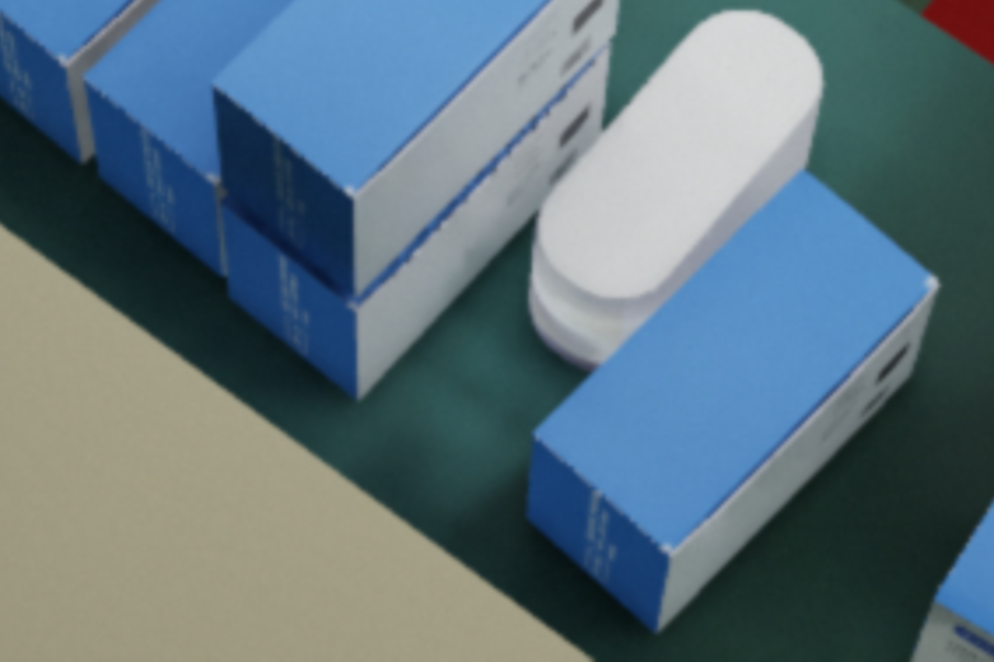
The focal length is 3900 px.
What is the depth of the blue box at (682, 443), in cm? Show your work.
True span ≈ 20.6 cm
Edges: (570, 556), (888, 238)
Span in the image = √((888 − 570)² + (556 − 238)²) = 450 px
Depth = focal length × true span ÷ span in the image = 3900 × 20.6 ÷ 450 = 178.5 cm
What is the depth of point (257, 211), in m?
1.75
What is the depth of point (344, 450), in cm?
182.8
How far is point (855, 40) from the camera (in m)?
1.92
